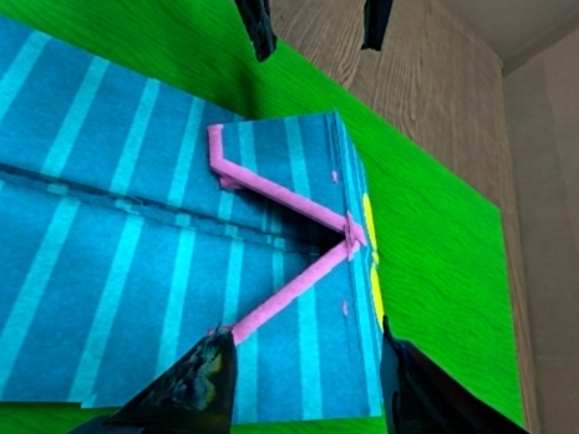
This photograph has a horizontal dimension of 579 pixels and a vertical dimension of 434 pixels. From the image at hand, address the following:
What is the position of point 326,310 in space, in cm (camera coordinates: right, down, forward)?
(1.7, 4.2, 14.5)

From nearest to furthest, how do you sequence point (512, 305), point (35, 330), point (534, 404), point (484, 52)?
point (35, 330) → point (534, 404) → point (512, 305) → point (484, 52)

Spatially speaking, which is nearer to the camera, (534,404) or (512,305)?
(534,404)

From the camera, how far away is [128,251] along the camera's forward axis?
14.5 centimetres

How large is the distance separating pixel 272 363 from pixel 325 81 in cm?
23.1

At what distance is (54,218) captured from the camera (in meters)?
0.14

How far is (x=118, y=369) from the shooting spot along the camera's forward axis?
0.13 meters

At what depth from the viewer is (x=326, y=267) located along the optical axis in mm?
152

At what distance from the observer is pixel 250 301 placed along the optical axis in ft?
0.54

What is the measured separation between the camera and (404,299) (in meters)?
0.23

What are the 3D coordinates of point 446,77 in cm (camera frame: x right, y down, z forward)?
(30.1, -26.7, 60.1)

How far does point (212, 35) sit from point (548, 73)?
30.65 inches

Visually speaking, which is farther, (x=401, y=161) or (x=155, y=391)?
(x=401, y=161)

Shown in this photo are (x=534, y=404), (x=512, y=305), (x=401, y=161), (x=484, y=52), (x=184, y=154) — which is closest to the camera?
(x=184, y=154)

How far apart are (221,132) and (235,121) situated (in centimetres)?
2.6

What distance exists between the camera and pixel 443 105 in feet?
1.82

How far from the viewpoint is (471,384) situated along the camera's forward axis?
0.789 ft

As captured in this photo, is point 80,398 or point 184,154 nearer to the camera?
point 80,398

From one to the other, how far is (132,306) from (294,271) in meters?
0.08

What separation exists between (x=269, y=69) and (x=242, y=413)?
0.22m

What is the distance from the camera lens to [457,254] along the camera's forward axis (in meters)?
0.29

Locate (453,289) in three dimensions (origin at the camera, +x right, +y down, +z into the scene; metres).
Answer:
(0.139, 0.061, 0.269)

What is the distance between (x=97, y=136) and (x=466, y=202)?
0.33 metres
